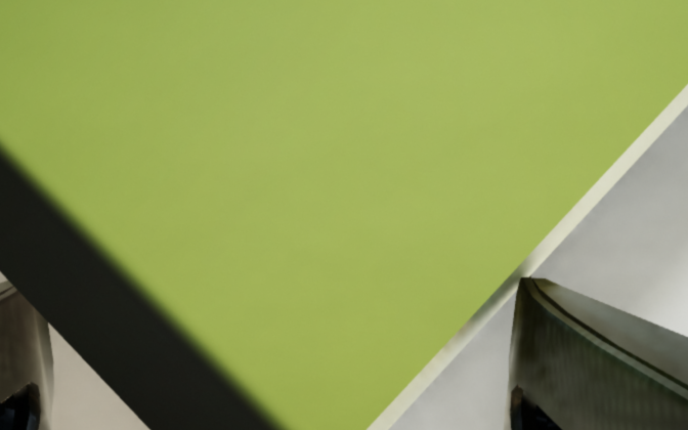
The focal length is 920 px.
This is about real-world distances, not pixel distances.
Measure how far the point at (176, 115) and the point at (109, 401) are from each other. Roughly 93 mm
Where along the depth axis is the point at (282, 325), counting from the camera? Roughly 76 mm
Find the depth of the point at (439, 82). Roughly 84 mm
